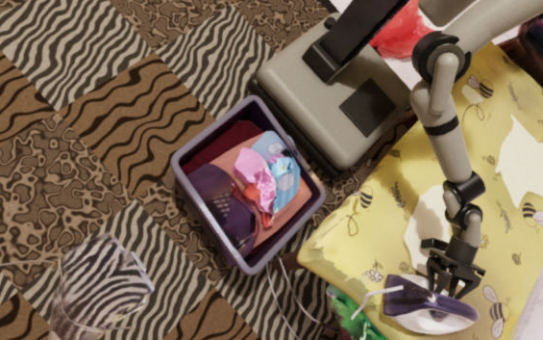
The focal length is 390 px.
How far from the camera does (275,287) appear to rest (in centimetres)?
133.0

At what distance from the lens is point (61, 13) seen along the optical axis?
4.402ft

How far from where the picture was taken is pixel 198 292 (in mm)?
1243

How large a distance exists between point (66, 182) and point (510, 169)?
1.341 metres

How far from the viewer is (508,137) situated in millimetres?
1202

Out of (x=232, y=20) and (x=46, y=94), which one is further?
(x=232, y=20)

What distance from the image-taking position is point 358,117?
1396 mm

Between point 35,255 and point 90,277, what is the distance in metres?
0.167

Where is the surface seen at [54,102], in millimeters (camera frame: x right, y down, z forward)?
(-704, -218, 1254)

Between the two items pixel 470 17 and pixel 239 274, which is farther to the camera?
pixel 239 274

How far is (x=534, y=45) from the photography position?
1.248 meters

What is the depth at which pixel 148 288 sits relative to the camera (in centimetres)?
119.7

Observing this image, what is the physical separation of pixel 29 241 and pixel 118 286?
0.940 feet

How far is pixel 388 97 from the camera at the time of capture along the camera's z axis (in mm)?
1467

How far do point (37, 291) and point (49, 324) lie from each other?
0.318ft

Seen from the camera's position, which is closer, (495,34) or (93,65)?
(495,34)

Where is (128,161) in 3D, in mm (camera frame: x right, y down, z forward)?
(-473, -28, 1281)
